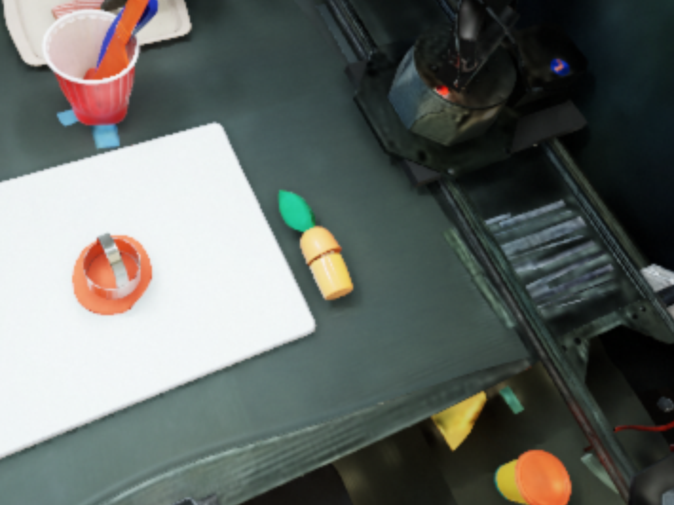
the white cutting board located at column 90, row 359 depth from viewpoint (centimeters): 57.1
the spot at pixel column 31, row 59 observed depth (centimeters): 66.5
the spot at pixel column 137, row 202 camera distance (centimeters): 64.5
